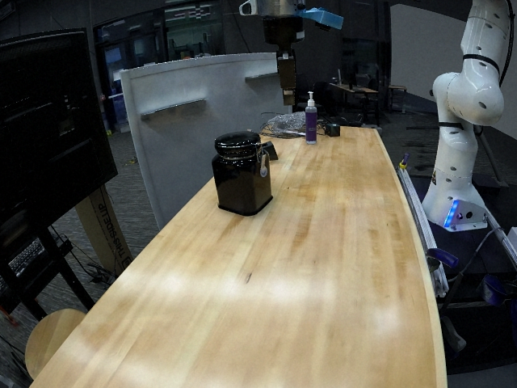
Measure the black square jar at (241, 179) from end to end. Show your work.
Physical span: about 20.1 cm
Opposite edges: (237, 131), (245, 216)
Span in the image = sqrt((245 - 237)^2 + (216 - 131)^2) = 85 px
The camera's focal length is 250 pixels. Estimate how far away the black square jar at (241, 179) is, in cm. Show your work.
Depth = focal length * physical span / span in the image = 250 * 20.1 / 85 = 59.1 cm
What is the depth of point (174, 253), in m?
0.497
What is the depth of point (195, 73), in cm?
118.3
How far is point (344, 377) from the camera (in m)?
0.255
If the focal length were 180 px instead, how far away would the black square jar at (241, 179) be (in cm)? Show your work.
Depth = focal length * physical span / span in the image = 180 * 20.1 / 85 = 42.6 cm
